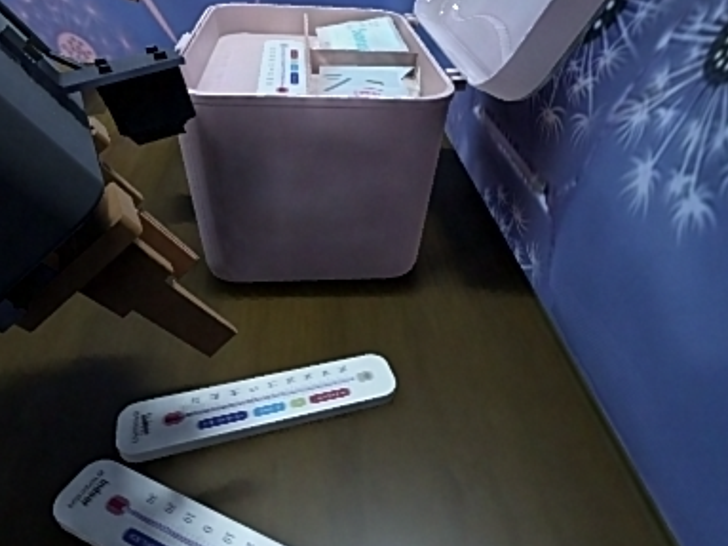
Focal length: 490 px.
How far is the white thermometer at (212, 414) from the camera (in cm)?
24.8
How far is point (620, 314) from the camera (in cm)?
26.0
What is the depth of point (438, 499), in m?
0.23
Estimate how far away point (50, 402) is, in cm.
25.9
